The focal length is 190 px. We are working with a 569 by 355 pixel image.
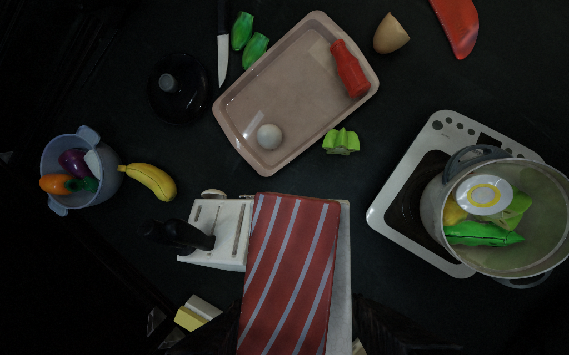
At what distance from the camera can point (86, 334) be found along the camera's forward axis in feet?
0.867

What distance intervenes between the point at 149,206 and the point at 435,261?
45.5 centimetres

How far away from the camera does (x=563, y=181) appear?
170 millimetres

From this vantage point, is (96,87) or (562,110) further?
(96,87)

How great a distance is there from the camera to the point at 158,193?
29.3 centimetres

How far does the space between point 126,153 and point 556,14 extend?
2.152 feet

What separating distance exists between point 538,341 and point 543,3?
1.402 ft

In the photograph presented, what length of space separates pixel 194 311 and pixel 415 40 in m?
0.535

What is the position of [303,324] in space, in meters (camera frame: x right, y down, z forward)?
(0.005, 0.040, 0.051)

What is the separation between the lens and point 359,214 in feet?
0.935

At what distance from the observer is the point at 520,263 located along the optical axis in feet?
0.614

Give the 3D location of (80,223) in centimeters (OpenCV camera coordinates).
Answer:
(-39.3, 8.8, 36.0)

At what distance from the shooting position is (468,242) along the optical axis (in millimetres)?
211

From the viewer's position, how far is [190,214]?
7.95 inches

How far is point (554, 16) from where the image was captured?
233 millimetres

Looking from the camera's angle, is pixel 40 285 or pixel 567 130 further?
pixel 40 285

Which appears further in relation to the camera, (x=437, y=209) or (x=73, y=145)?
(x=73, y=145)
